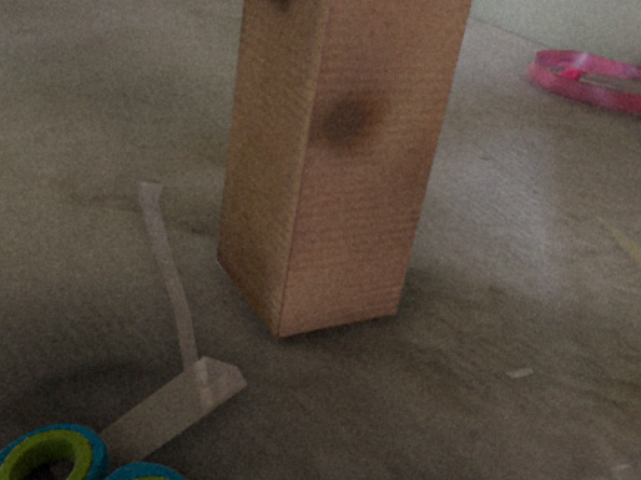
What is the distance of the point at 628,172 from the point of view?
506 mm

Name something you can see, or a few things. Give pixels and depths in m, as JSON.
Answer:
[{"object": "white paper strip", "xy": [188, 389], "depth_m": 0.240}, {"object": "pink ribbon", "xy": [607, 70], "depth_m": 0.707}, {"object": "narrow strip", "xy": [183, 312], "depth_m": 0.279}, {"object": "brown cardboard box", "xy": [299, 245], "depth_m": 0.257}]

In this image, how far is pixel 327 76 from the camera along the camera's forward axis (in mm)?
229

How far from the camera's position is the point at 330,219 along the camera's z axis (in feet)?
0.848

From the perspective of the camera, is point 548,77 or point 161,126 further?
point 548,77

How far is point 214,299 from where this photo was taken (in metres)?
0.295

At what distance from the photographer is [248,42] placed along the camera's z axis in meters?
0.265

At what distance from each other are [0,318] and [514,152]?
35.0cm

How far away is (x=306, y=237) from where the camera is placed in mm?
257

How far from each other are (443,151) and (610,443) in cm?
26.4

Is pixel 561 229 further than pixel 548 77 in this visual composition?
No

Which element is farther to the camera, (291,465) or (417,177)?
(417,177)

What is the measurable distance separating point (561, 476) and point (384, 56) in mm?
145

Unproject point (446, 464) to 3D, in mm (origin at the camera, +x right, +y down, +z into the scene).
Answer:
(40, 70, 233)

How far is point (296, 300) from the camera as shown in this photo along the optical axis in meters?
0.270

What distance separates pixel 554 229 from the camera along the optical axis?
402mm

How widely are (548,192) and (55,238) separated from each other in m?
0.283

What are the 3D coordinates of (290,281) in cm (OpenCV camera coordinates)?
(-1.0, 1.4, 26.4)
